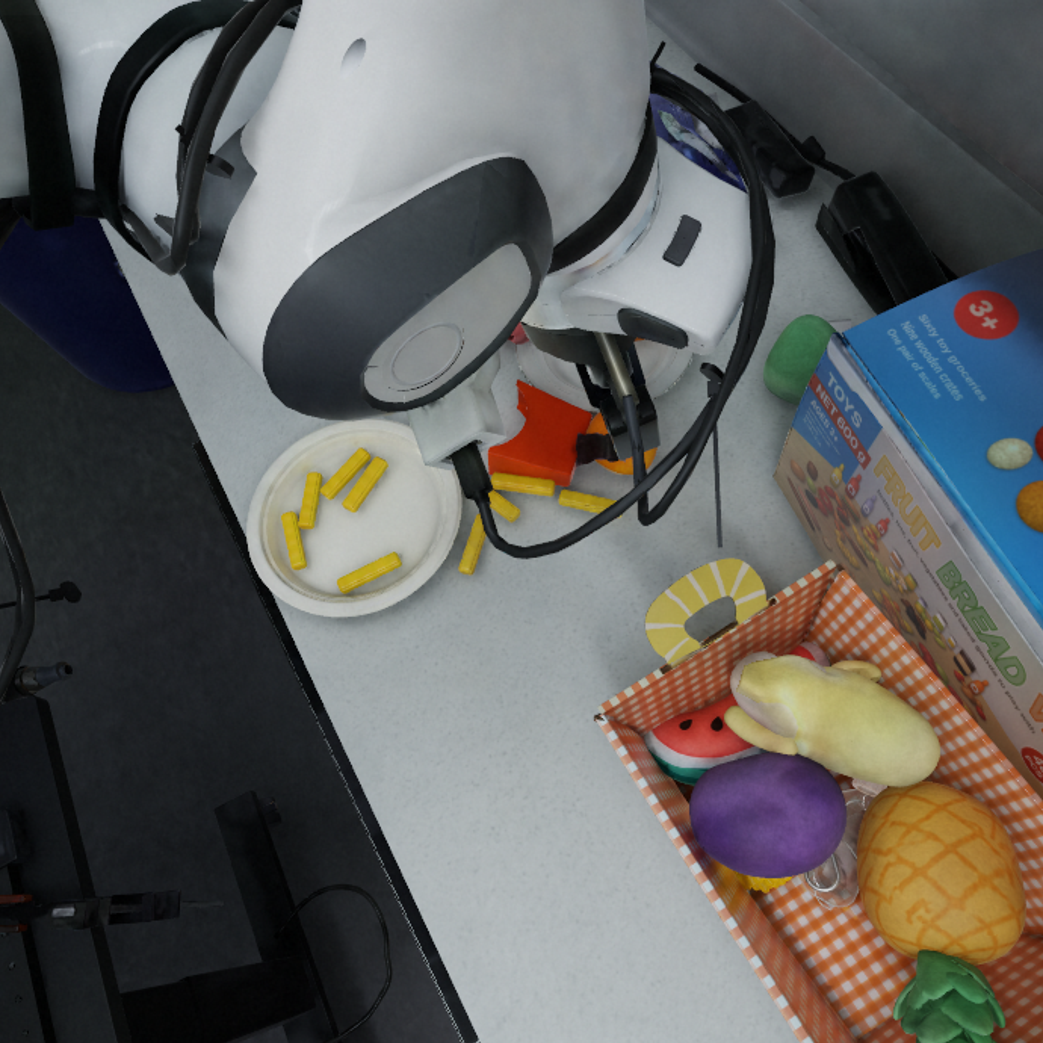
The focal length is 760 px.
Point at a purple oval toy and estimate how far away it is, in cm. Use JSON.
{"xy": [791, 806], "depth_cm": 42.0}
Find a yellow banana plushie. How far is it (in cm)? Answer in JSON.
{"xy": [871, 723], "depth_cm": 43.4}
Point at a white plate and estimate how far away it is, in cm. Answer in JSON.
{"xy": [398, 502], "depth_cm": 63.6}
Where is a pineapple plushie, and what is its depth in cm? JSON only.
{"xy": [936, 883], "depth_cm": 40.1}
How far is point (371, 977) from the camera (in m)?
1.310
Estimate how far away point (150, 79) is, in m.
0.237
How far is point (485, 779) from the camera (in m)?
0.549
